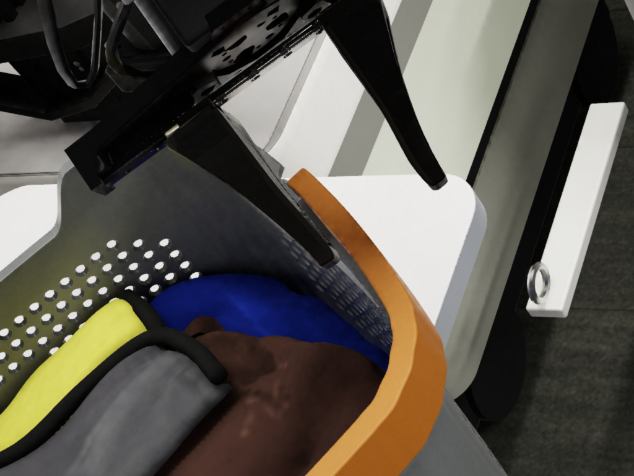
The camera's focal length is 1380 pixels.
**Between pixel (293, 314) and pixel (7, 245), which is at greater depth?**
pixel (7, 245)

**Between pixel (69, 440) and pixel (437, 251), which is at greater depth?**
pixel (437, 251)

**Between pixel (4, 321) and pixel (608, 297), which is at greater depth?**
pixel (608, 297)

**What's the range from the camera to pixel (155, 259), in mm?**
729

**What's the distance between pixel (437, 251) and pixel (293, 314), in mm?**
130

